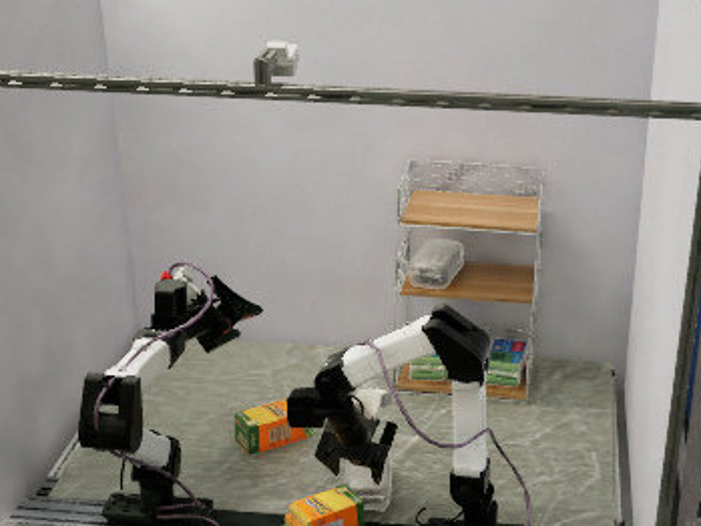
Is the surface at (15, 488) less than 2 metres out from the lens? No
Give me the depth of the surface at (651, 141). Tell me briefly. 2.71 metres.
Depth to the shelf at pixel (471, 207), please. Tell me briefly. About 2.84 metres.
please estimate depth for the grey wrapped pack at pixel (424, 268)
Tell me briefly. Somewhere near 2.82 metres.
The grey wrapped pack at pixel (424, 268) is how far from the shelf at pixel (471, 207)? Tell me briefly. It comes to 0.17 metres.
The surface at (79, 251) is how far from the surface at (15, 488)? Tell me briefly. About 0.54 metres.
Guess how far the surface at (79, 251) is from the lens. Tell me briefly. 2.81 metres from the camera.
